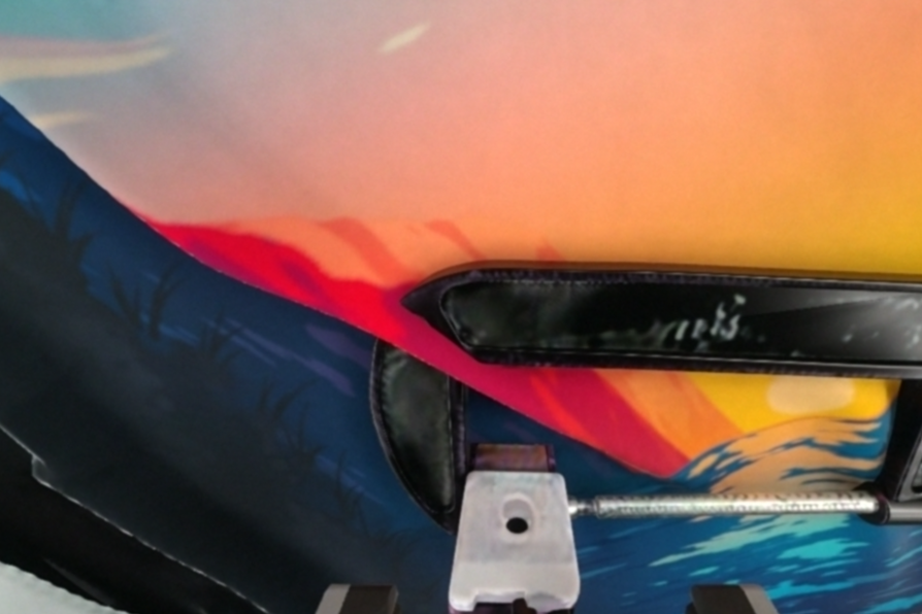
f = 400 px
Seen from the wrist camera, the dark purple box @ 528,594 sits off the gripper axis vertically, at four centimetres down.
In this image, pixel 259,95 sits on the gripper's left.
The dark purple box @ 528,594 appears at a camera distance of thirteen centimetres.
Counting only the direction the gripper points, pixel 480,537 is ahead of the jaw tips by five centimetres.
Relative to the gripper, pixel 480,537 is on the left.
